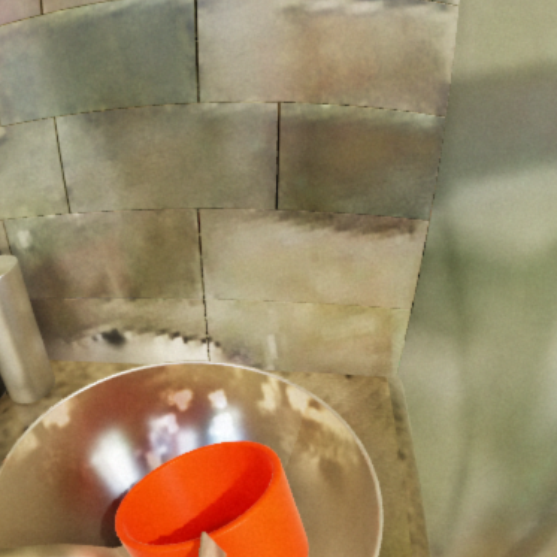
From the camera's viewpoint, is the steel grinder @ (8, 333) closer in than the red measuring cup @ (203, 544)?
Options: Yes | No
No
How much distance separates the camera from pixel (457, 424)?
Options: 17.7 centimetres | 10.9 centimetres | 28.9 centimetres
28.9 centimetres
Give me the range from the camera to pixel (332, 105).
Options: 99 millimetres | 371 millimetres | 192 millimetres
192 millimetres
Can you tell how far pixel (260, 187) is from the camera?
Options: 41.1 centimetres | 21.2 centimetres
21.2 centimetres
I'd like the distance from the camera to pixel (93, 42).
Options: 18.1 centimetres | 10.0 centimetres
18.1 centimetres
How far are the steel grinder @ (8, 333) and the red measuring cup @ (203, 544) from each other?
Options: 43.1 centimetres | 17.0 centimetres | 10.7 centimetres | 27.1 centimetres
17.0 centimetres
